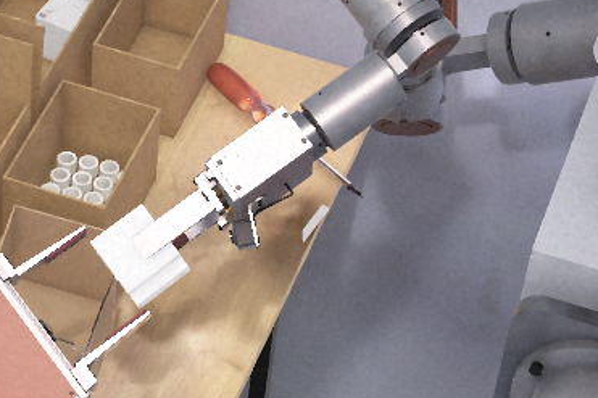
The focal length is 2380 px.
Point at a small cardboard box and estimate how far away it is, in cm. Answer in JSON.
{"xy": [176, 42], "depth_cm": 268.8}
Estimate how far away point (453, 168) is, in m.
2.730
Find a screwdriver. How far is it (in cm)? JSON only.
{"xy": [250, 100], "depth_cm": 260.3}
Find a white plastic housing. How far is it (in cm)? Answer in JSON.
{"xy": [134, 277], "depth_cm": 204.4}
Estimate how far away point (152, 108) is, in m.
2.465
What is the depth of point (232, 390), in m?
2.342
